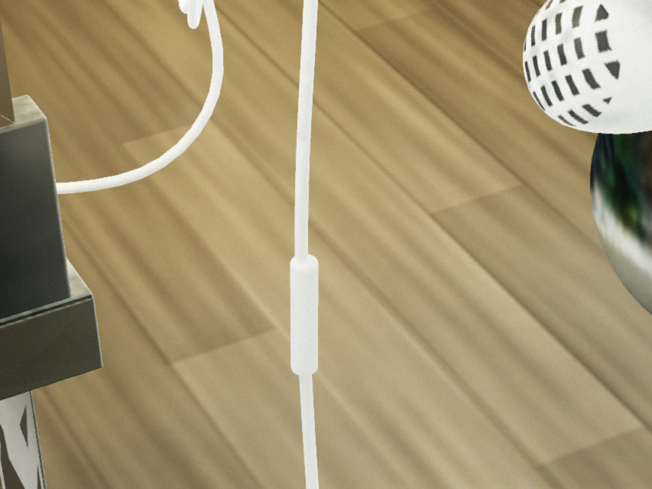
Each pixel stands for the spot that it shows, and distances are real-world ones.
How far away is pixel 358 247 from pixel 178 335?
247 millimetres

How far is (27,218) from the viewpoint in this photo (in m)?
0.714

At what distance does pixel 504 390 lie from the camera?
2051 millimetres

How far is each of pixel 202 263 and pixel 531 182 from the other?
1.322 ft

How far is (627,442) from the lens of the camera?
197.7cm

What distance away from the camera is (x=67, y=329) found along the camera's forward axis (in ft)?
2.439

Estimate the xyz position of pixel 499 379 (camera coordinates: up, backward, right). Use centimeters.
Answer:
(-13.7, -206.7, 17.6)

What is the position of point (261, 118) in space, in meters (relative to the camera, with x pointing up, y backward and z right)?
(0.155, -2.520, -0.080)

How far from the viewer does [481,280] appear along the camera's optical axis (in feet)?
7.258

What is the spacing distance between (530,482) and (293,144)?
26.68 inches

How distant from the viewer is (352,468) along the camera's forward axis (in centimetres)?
196.1

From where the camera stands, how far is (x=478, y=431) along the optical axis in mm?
2000

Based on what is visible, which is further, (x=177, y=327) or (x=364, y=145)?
(x=364, y=145)

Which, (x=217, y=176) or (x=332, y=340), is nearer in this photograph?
(x=332, y=340)

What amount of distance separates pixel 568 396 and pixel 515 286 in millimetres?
197

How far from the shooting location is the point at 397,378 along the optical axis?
2.075 meters

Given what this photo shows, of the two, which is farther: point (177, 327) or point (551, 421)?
point (177, 327)

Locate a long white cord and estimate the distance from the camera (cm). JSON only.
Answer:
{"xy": [303, 308], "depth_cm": 80.5}
